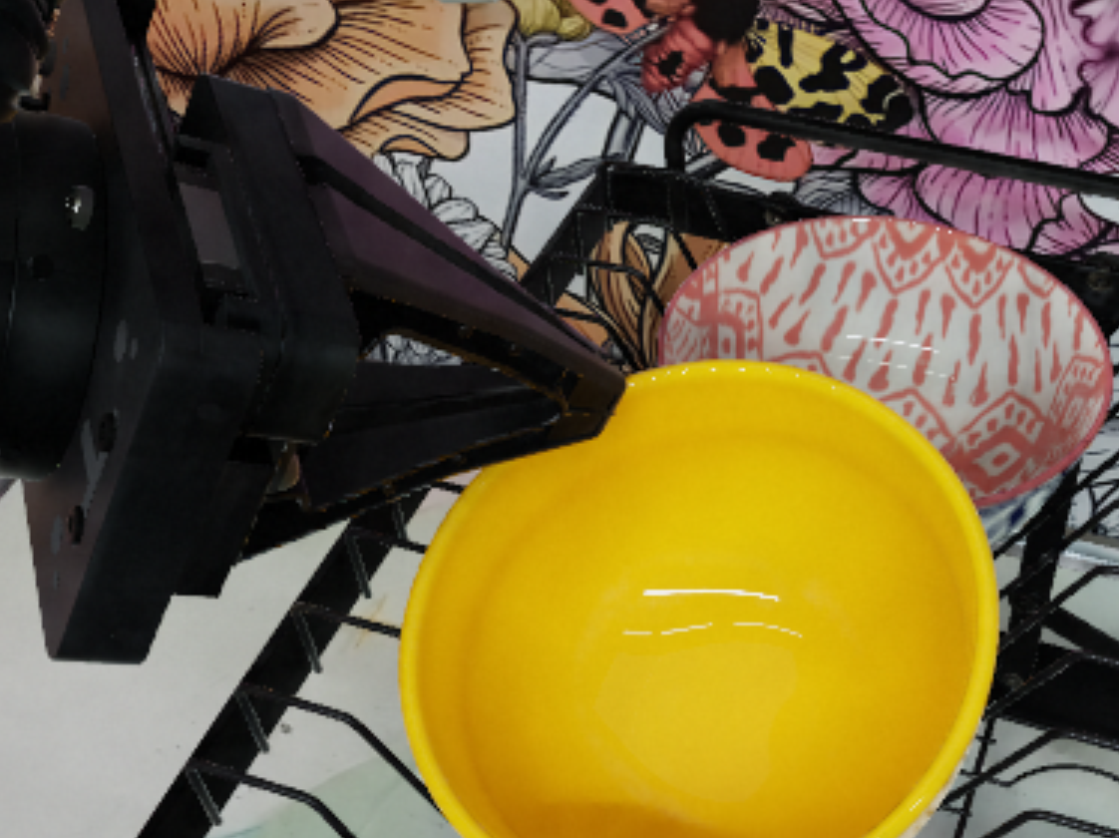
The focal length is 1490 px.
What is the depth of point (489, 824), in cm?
27.0
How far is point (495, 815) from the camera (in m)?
0.278
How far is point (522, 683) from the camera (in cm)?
31.1
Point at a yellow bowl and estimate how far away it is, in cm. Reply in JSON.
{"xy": [764, 743], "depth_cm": 31.4}
